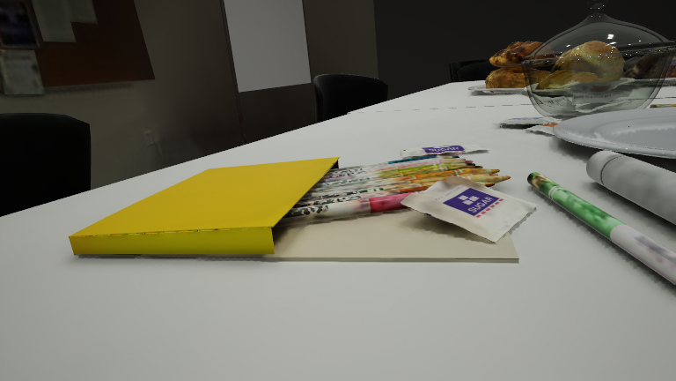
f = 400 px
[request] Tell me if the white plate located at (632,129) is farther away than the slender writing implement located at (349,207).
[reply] yes
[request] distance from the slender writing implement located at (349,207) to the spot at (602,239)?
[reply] 98 mm
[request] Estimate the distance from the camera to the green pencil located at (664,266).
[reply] 112 mm
